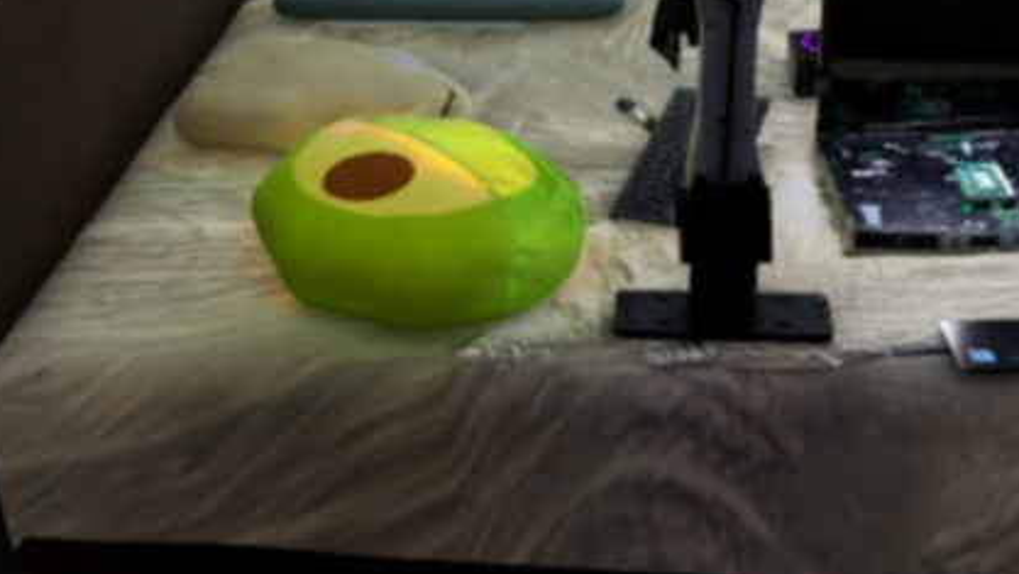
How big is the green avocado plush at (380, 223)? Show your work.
Physical size ≈ 33.3 cm
Opposite edges: (254, 223), (586, 223)
Size in the image = 586 − 254 = 332 px
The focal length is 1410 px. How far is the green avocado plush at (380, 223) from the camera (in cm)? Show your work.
Depth = focal length × physical size / size in the image = 1410 × 33.3 / 332 = 141.4 cm
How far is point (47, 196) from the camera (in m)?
1.53
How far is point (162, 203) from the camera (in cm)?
159.8
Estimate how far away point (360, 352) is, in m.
1.32
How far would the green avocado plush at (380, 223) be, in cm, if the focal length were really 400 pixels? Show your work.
Depth = focal length × physical size / size in the image = 400 × 33.3 / 332 = 40.1 cm
